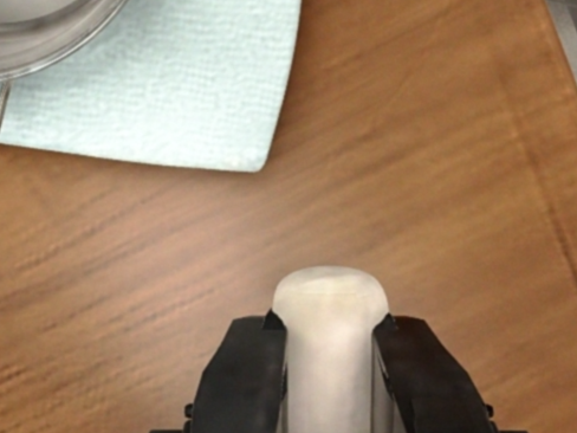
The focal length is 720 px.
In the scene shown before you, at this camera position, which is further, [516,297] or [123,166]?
[516,297]

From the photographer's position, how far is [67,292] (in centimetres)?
22.1

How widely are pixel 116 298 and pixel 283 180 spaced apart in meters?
0.064

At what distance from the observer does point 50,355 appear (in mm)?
228

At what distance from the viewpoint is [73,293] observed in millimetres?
221

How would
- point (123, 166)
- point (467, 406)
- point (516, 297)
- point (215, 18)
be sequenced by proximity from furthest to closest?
point (516, 297) > point (123, 166) > point (215, 18) > point (467, 406)

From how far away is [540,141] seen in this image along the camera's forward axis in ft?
0.691

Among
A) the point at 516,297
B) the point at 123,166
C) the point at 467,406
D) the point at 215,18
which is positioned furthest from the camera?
the point at 516,297

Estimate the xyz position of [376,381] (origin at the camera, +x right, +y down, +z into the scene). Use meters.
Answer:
(0.017, 0.032, 0.139)

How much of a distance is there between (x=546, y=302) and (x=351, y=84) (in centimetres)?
9.5

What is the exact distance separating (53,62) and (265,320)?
2.79 inches

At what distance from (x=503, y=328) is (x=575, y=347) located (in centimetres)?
2.6

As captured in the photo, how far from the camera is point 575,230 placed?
22.1 centimetres

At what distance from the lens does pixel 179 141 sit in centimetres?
19.3

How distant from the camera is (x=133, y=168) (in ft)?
0.681

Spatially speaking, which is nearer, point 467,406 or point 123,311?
point 467,406

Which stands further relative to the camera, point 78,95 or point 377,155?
point 377,155

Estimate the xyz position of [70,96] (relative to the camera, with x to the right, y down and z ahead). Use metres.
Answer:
(-0.057, -0.031, 0.188)

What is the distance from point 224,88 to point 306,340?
0.077 metres

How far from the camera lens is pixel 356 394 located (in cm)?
14.6

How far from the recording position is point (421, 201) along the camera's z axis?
0.216 m

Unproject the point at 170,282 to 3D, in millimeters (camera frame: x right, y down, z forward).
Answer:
(-36, 20, 221)

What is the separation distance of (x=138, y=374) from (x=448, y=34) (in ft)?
0.461
